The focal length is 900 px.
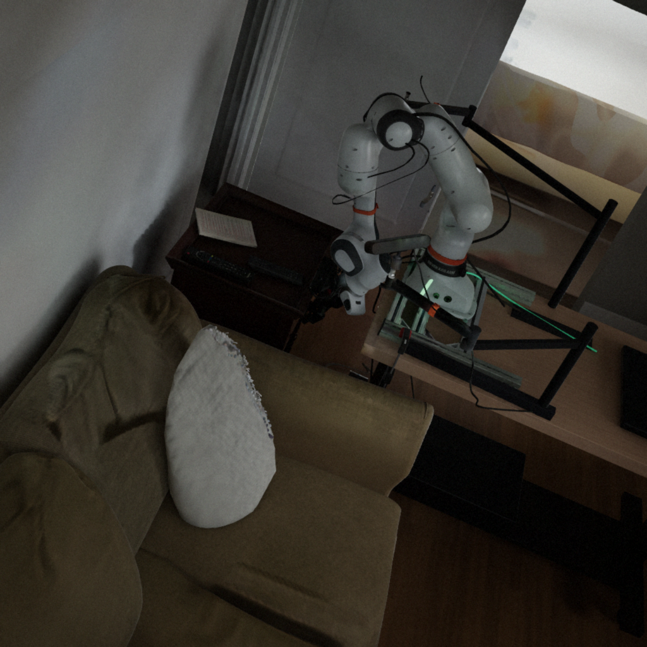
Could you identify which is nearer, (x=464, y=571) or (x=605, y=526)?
(x=464, y=571)

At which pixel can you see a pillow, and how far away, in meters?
[218, 467], 2.078 meters

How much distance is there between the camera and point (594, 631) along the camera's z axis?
2.898 meters

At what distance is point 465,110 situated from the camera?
2.950 m

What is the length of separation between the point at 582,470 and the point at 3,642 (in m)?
2.520

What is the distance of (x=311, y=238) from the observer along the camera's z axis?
2.923 m

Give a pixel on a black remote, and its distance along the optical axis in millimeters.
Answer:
[232, 270], 2615 millimeters

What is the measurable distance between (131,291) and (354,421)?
0.636 meters

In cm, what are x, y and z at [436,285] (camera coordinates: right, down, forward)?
(32.8, -11.1, 261.9)

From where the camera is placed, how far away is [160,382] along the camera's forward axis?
210.1cm

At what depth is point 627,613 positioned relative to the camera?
2.841m

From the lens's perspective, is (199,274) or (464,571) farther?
(464,571)

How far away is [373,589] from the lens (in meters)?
2.133

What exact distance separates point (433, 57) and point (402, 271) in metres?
1.252

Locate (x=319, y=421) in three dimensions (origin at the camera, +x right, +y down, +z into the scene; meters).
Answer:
(-0.010, 0.246, 2.280)

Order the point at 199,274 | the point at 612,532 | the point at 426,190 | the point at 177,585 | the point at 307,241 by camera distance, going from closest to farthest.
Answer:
the point at 177,585 → the point at 199,274 → the point at 307,241 → the point at 612,532 → the point at 426,190

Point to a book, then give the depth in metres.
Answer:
[232,227], 2.798 metres

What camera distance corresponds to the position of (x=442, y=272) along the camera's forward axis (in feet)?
8.531

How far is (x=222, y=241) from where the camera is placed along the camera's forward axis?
275.9cm

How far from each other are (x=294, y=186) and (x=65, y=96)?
2.527 metres
